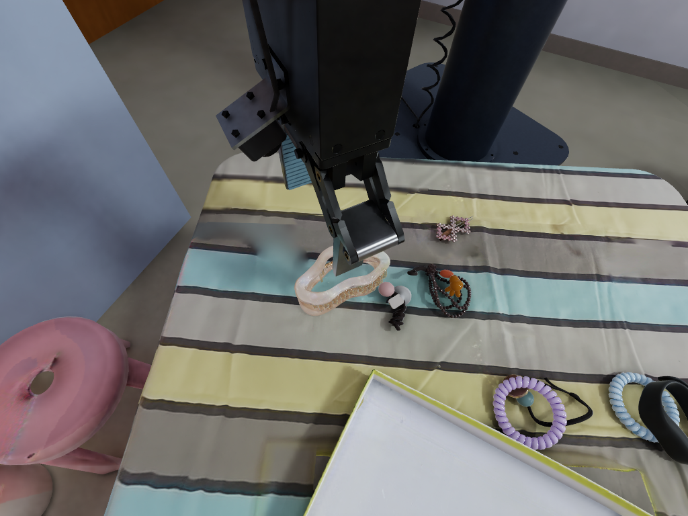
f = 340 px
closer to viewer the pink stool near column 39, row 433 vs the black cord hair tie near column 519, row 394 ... the black cord hair tie
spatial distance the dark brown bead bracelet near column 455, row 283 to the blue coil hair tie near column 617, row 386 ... 164mm
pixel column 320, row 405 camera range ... 291mm
